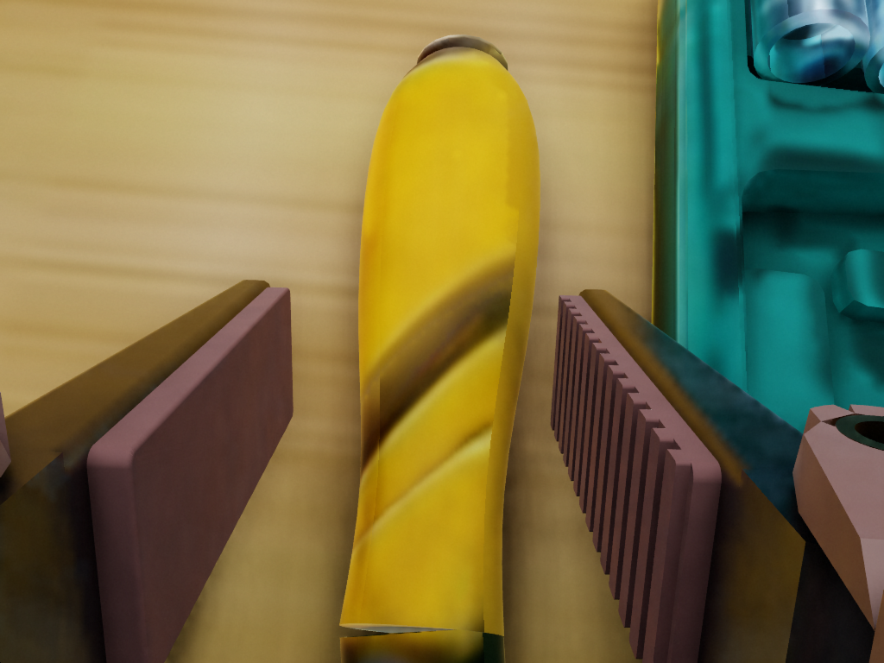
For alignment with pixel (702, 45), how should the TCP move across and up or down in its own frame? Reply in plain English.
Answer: To center pixel (702, 45) on the tool axis, the gripper moves 1.9 in to the right and 1.8 in up.
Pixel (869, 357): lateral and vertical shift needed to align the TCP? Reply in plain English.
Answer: Go 2.9 in to the right and 0.2 in down.
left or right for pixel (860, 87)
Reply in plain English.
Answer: From what I can see, right.
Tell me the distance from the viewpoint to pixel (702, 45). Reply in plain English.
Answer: Roughly 5.2 in.
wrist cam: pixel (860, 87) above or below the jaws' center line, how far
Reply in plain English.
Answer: Shift 1.5 in up to line up.
